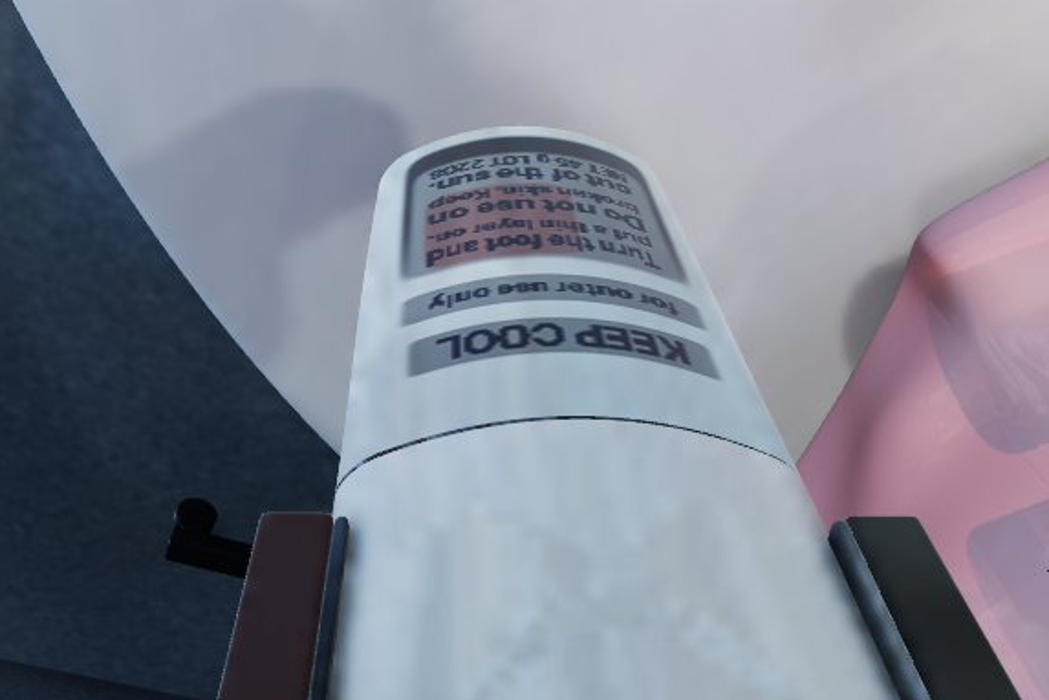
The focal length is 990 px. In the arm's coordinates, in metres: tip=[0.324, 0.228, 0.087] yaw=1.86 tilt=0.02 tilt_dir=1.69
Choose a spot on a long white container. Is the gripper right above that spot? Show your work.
Long white container: pixel (519, 268)
Where the gripper would land: (522, 211)
Gap right in the image ≈ -0.004 m
Gap up in the image ≈ 0.014 m, after correcting for the viewing angle (in raw pixels, the point is below the landing spot)
Image right, in the arm's axes = (cos(yaw), sin(yaw)) = (cos(1.86), sin(1.86)) = (-0.285, 0.958)
Image up, in the arm's axes = (-sin(yaw), cos(yaw)) = (-0.958, -0.285)
Move = gap right · image right + gap up · image up = -0.004 · (-0.285, 0.958) + 0.014 · (-0.958, -0.285) = (-0.012, -0.008) m
Target = tip + move = (0.324, 0.228) + (-0.012, -0.008) = (0.312, 0.220) m
Distance to move = √((-0.012)² + (-0.008)²) = 0.014 m
Lined up (within 0.02 m)? 0.014 < 0.02, so yes
